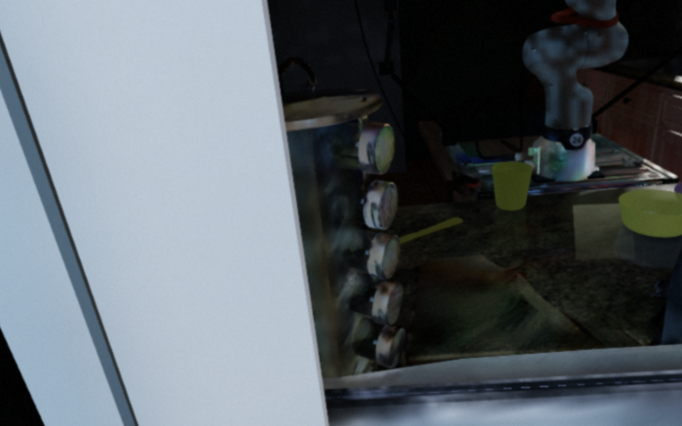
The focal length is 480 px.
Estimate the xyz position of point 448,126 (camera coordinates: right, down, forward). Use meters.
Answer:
(0.440, -0.354, 1.968)

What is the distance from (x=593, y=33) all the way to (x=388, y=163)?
97.4cm

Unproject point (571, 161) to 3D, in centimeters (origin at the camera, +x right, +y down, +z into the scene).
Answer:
(60.5, -13.5, 126.7)

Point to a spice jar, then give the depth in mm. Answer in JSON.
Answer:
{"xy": [373, 339], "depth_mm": 518}

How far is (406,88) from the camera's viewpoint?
1.533 metres

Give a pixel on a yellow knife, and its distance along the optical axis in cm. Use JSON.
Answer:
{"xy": [433, 229], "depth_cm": 92.0}

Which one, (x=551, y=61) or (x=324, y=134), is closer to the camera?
(x=324, y=134)

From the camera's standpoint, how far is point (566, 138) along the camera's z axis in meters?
1.248

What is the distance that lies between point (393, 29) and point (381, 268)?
2.391ft

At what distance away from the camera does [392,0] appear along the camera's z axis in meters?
0.957

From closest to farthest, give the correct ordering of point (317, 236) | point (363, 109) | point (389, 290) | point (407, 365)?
point (363, 109) < point (317, 236) < point (389, 290) < point (407, 365)

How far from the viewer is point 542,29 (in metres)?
1.203

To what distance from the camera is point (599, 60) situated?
1.186 m

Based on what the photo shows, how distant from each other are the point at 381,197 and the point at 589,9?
95.2 cm

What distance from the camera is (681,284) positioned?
573 mm

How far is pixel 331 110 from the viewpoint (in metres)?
0.409

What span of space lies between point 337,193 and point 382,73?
3.581ft

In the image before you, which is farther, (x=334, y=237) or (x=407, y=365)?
(x=407, y=365)

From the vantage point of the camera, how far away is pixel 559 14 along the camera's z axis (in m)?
1.175

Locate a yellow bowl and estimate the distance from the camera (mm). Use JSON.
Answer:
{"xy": [654, 210], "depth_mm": 890}

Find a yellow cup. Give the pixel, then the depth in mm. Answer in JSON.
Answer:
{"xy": [511, 192], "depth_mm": 952}
